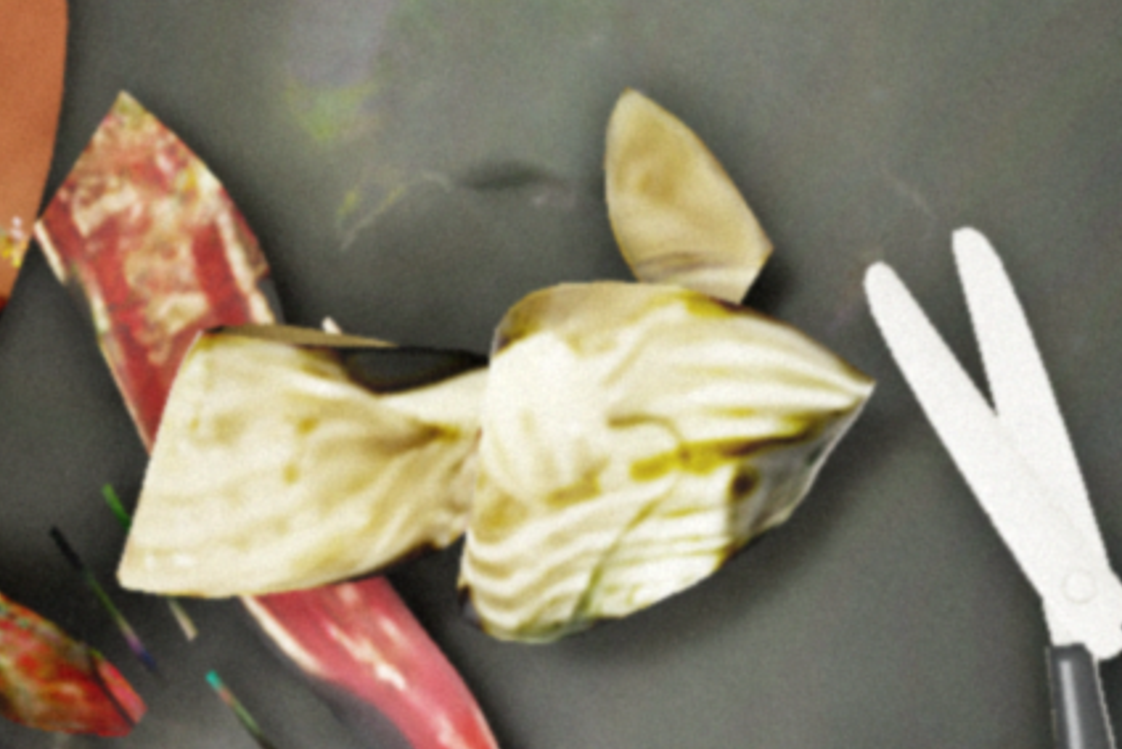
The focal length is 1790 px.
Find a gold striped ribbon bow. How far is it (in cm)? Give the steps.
Location: (691, 414)
Opposite edges: (204, 596), (750, 283)
Size in pixels = sqrt((750 - 204)**2 + (596 - 283)**2) = 629 px
True size ~ 9.8 cm
Distance = focal length * true size / size in pixels = 1790 * 9.8 / 629 = 27.9 cm
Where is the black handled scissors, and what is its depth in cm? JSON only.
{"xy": [1073, 562], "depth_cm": 28.9}
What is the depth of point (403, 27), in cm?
31.2
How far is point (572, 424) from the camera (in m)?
0.263
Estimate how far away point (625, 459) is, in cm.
26.3
